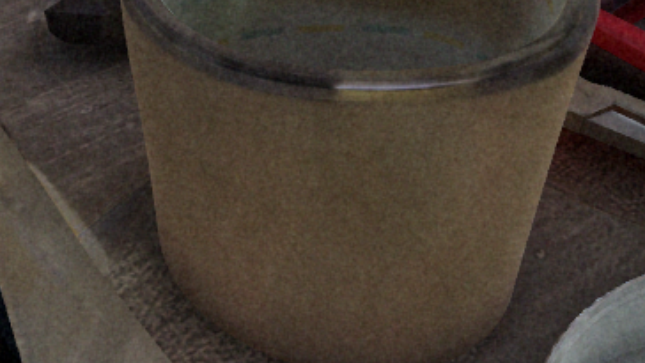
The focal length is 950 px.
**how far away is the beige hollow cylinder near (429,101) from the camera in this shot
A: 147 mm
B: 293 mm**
A

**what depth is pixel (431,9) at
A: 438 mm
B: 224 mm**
B

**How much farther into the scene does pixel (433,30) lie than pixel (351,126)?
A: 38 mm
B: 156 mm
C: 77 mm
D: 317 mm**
C

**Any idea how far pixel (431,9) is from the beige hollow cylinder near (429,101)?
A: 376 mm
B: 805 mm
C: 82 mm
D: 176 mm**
C

